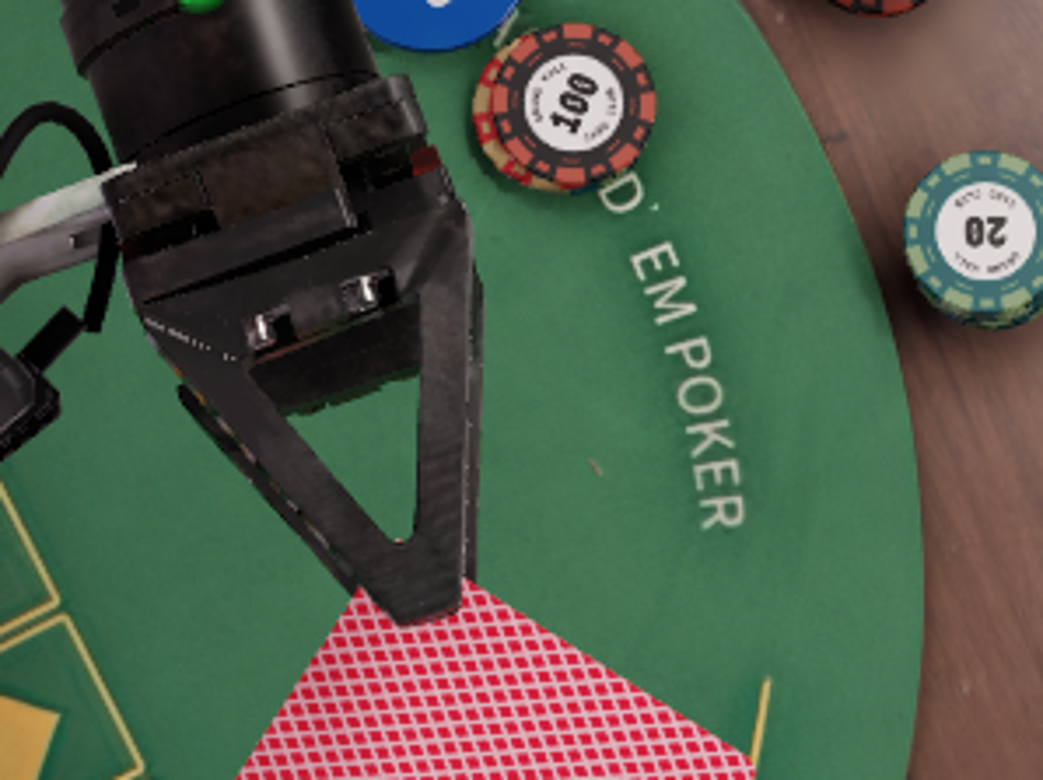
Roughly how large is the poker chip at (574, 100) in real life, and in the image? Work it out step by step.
Actual size ≈ 4.0 cm
Edge pixels: (574, 25), (574, 185)
Size in the image = 185 - 25 = 160 px
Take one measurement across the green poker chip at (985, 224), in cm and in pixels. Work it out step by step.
Actual size ≈ 4.0 cm
Edge pixels: (985, 151), (985, 313)
Size in the image = 313 - 151 = 162 px
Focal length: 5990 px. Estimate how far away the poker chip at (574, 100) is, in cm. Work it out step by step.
Depth = focal length * actual size / size in the image = 5990 * 4.0 / 160 = 149.8 cm
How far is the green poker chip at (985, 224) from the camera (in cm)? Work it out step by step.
Depth = focal length * actual size / size in the image = 5990 * 4.0 / 162 = 147.9 cm
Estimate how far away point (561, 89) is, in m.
1.452
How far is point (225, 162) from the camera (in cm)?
117.1
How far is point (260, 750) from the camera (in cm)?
120.7
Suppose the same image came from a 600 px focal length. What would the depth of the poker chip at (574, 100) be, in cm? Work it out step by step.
Depth = focal length * actual size / size in the image = 600 * 4.0 / 160 = 15.0 cm
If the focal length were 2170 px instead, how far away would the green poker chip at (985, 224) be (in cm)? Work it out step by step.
Depth = focal length * actual size / size in the image = 2170 * 4.0 / 162 = 53.6 cm
